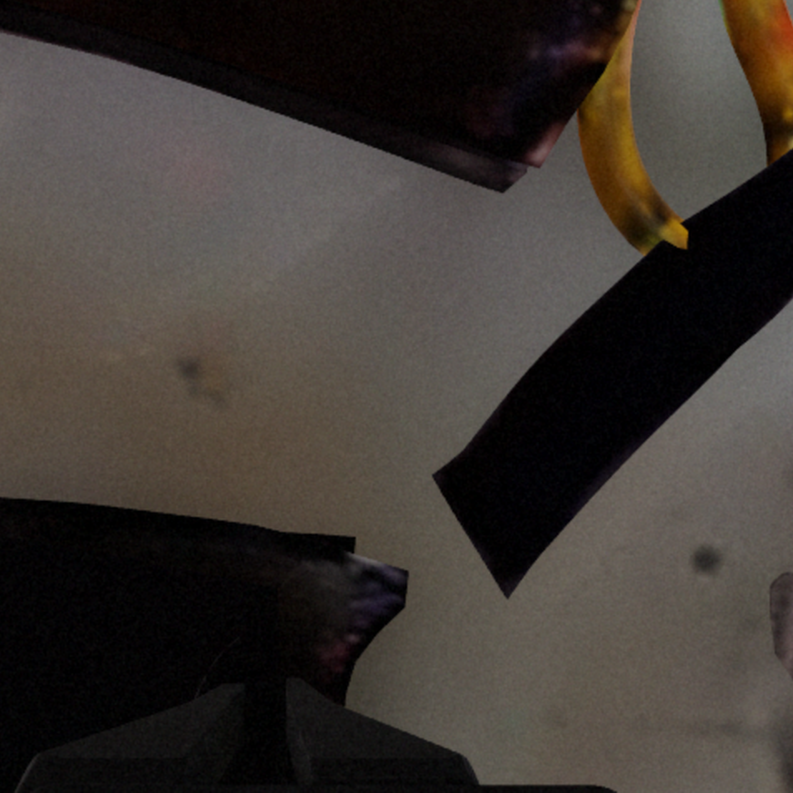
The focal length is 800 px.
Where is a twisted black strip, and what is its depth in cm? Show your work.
Pixel: (542, 414)
Opposite edges: (597, 299), (695, 392)
Span in the image = √((695 − 597)² + (392 − 299)²) = 135 px
True span ≈ 3.0 cm
Distance from the camera = focal length × true span / span in the image = 800 × 3.0 / 135 = 17.8 cm
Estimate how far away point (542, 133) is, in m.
0.163
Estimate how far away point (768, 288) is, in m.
0.173
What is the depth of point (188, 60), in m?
0.168
